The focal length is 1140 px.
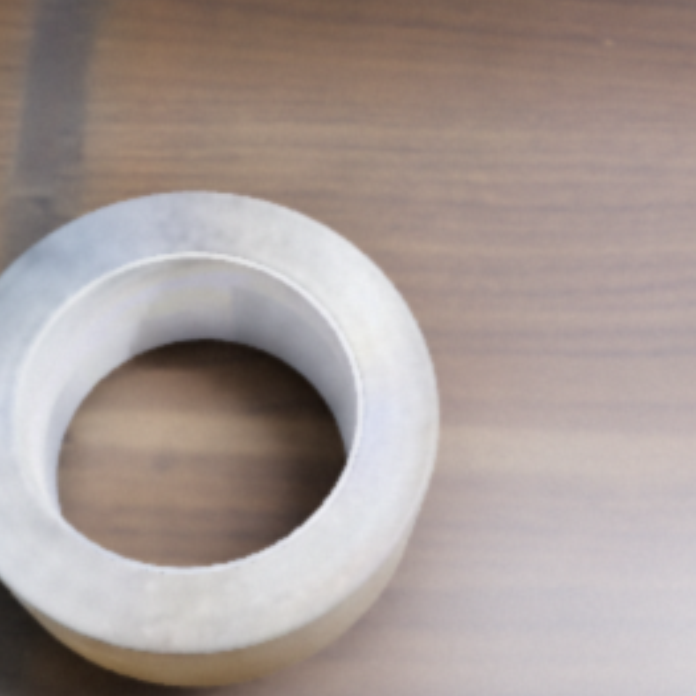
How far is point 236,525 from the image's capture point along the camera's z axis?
0.29 metres

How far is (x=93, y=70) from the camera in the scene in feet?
1.14

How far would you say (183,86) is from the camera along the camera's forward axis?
0.35 metres

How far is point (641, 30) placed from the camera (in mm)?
366

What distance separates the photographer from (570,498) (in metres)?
0.30

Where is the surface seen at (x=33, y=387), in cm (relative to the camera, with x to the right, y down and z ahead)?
(-7.4, 1.0, 26.3)

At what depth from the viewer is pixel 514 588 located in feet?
0.94

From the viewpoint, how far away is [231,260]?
27.2 centimetres

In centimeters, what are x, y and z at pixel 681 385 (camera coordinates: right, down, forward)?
(9.0, 1.1, 31.4)

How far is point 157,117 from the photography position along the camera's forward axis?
34.2 cm

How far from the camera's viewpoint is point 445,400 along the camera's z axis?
0.31 meters
